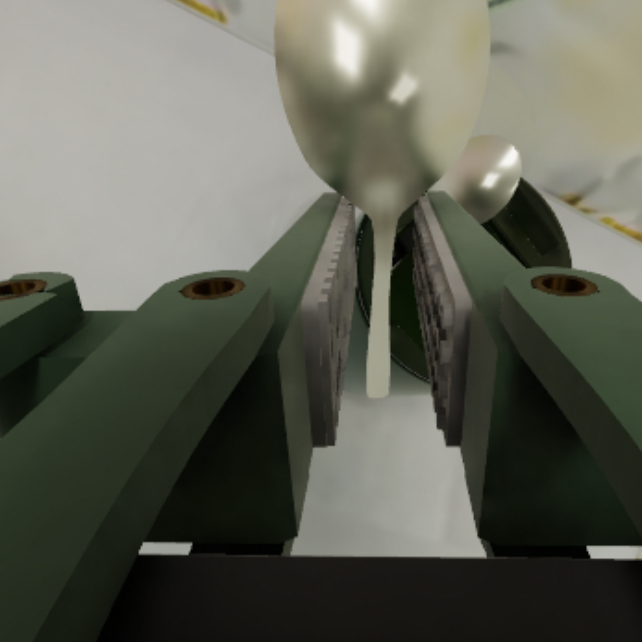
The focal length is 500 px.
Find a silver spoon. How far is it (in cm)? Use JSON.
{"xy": [400, 6], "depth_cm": 7.9}
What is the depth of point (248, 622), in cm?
2.3
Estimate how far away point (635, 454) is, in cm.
2.6
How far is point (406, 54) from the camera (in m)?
0.081
